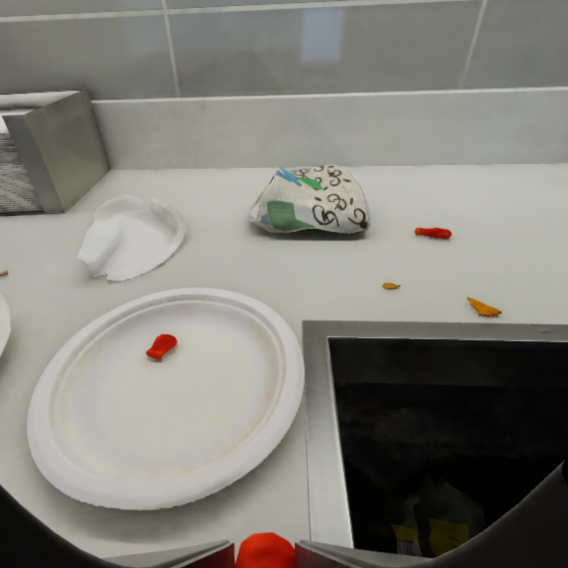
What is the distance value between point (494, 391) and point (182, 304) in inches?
21.79

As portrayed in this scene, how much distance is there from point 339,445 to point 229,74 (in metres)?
0.489

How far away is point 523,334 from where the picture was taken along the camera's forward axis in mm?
240

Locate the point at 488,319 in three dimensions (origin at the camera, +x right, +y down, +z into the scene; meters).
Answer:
(0.145, 0.025, 0.253)

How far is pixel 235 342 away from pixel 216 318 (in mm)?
28

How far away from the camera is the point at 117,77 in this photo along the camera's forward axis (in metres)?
0.466

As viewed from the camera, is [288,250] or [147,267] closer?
[147,267]

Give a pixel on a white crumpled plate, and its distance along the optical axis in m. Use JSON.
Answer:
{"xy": [135, 231], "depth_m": 0.357}

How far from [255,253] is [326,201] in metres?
0.086

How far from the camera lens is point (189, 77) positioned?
46.8 centimetres

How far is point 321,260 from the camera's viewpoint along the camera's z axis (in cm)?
31.4

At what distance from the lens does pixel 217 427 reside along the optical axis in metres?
0.180

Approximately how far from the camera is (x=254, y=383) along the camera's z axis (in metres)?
0.203

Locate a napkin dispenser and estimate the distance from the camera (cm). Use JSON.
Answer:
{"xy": [58, 132], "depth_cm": 38.4}

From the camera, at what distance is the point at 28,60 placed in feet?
1.481

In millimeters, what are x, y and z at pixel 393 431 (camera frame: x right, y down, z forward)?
(169, 230, 546)

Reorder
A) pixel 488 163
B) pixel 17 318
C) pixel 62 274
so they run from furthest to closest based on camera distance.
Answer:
pixel 488 163
pixel 62 274
pixel 17 318

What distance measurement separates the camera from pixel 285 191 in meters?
0.320

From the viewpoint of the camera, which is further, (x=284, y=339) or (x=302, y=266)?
(x=302, y=266)
